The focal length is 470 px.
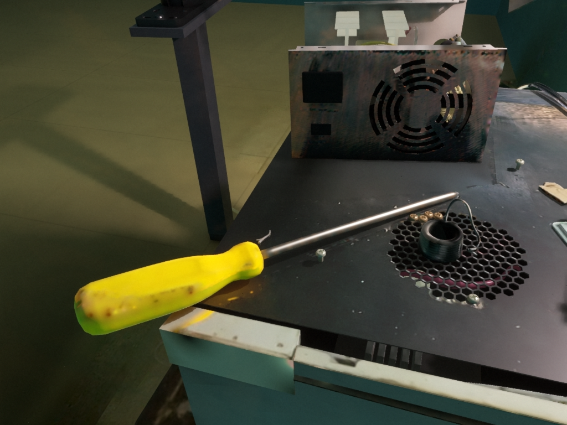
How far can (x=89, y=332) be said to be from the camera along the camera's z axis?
22.8 cm

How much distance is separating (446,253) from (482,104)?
0.423 ft

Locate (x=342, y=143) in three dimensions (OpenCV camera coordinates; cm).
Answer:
(4.6, -5.4, 36.3)

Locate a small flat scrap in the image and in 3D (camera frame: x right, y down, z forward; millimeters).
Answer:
[551,190], at (185, -16, 322)

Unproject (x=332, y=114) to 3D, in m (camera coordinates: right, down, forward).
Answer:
(0.037, -0.074, 0.351)

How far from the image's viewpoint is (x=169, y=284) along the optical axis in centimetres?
23.6

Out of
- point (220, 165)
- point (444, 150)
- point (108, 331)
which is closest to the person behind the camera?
point (108, 331)

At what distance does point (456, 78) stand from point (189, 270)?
0.740 feet

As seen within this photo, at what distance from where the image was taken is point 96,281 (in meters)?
0.23

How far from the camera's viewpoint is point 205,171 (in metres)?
0.87

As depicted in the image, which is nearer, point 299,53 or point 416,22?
point 299,53

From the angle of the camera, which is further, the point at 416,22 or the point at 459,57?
the point at 416,22

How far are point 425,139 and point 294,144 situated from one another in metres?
0.10

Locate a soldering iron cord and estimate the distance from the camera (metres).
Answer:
[562, 102], 0.423 metres

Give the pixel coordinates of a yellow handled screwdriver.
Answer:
(104, 310)

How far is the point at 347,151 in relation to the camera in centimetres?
36.7

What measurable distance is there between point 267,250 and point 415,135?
159 millimetres

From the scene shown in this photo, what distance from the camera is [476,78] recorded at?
0.32 meters

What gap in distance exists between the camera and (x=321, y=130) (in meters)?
0.36

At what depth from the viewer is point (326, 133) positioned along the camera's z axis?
36.0cm
